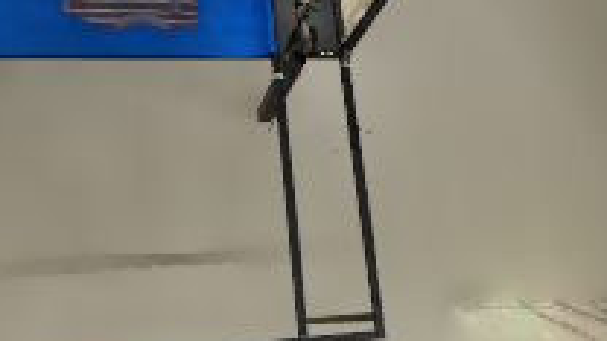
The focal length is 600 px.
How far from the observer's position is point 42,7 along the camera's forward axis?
1365 millimetres

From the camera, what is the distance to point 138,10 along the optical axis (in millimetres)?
1415

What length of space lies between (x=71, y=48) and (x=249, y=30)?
16.52 inches

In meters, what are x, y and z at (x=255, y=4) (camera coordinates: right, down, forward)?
(-0.125, -0.412, 1.493)

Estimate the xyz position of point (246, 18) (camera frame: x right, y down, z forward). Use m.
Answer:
(-0.145, -0.373, 1.481)

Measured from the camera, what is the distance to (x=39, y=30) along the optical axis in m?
1.35

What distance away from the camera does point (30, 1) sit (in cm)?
136.1

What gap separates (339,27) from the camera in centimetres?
151.7

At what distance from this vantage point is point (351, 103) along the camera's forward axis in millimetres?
1478

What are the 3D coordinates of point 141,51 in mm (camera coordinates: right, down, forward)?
(-384, -281, 1396)

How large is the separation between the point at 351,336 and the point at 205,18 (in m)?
0.82

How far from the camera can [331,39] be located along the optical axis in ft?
5.01

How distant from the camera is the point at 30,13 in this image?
1355 mm

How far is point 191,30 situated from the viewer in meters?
1.44
